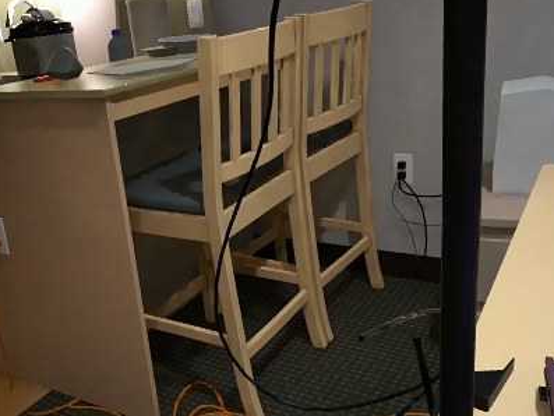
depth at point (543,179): 1.267 m
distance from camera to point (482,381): 0.663 m
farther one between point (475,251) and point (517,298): Point (517,298)
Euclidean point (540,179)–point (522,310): 0.520 m
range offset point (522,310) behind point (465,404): 0.317 m
